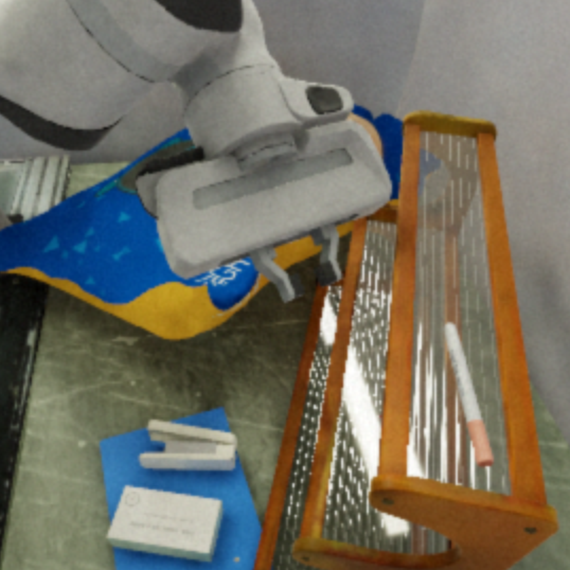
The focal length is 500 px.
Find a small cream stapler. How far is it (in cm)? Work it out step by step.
Position in the image: (202, 443)
Endpoints: (152, 443), (237, 448)
Span in the image = sqrt((237 - 152)^2 + (448 - 443)^2) = 85 px
Real span: about 10.8 cm
Depth = focal length * real span / span in the image = 500 * 10.8 / 85 = 63.5 cm
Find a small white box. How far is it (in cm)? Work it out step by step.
Position in the image: (159, 535)
Endpoints: (114, 515), (217, 531)
Span in the image = sqrt((217 - 114)^2 + (531 - 515)^2) = 104 px
Real span: about 11.4 cm
Depth = focal length * real span / span in the image = 500 * 11.4 / 104 = 54.8 cm
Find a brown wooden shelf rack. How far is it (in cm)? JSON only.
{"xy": [337, 511], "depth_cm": 44.2}
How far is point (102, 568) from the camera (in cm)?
55.0
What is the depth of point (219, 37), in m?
0.344
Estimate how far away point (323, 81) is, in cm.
104.3
